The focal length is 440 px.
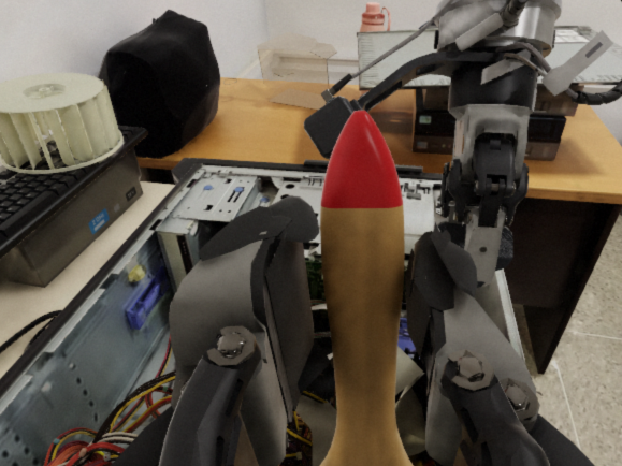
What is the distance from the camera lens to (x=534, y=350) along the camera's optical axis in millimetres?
1450

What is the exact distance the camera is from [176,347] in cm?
9.4

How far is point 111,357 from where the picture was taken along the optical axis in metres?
0.511

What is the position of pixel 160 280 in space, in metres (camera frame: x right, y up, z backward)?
(-0.194, -0.062, -0.584)

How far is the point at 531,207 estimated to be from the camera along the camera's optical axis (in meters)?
1.031

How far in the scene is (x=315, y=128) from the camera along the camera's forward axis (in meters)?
0.276

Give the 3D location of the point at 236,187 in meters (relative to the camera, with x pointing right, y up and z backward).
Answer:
(-0.104, 0.065, -0.632)

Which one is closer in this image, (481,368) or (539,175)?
(481,368)

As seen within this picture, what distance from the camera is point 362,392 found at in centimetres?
13.5

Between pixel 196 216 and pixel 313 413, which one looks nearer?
pixel 313 413

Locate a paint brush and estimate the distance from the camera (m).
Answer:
(357,278), 0.123 m

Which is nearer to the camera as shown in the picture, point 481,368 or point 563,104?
point 481,368

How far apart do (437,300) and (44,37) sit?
3.535 feet

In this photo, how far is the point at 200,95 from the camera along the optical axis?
1039mm

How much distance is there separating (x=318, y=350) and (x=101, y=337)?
0.433 meters

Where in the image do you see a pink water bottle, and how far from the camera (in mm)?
(369,22), 1205 mm

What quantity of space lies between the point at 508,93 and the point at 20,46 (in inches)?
37.27

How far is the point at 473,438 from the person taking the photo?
74mm

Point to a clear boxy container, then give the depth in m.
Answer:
(286, 61), 1.240 m

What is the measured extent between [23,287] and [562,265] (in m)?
1.176

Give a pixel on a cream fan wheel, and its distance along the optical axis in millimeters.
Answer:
(89, 106), 737 millimeters
